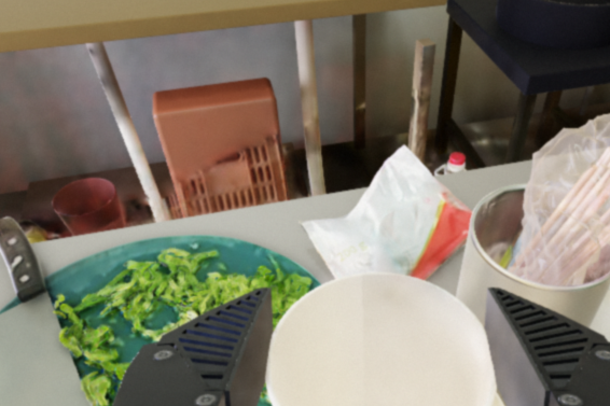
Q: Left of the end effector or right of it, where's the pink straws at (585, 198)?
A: Right
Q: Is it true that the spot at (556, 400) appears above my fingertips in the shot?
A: No
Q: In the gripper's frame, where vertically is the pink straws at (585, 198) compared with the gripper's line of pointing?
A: 1.5cm up
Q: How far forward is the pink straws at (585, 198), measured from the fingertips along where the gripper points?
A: 13.0cm
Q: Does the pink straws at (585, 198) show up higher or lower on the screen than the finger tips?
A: Higher
